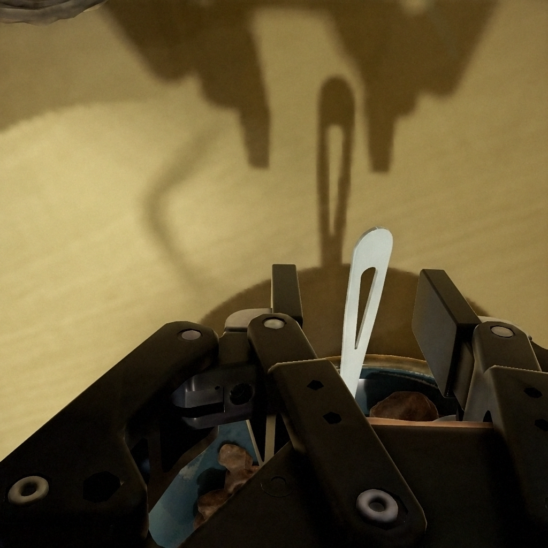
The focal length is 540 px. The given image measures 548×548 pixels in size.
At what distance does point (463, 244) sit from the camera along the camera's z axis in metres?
0.217

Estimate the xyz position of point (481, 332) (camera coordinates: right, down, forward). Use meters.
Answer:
(0.047, 0.013, 0.122)

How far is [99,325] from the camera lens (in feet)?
0.766

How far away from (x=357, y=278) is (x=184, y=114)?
0.090m

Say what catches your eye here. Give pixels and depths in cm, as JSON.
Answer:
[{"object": "white plastic spoon", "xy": [377, 256], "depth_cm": 16.5}]

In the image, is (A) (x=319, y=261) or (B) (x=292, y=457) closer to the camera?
(B) (x=292, y=457)

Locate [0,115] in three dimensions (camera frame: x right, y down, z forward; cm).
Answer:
(-10.1, -5.9, 20.0)

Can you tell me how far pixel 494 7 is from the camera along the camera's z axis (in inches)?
7.27

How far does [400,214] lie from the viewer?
8.38 inches

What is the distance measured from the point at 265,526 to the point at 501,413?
0.143 feet

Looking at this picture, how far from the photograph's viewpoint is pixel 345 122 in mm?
200

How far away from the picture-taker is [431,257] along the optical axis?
220mm

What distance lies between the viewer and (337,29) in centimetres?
18.8

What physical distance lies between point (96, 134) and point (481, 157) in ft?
0.476

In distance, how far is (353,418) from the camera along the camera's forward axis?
0.085 meters

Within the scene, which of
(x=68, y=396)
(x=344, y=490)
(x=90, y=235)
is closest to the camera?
(x=344, y=490)

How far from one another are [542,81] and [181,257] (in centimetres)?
15.0

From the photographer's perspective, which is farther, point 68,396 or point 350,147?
point 68,396
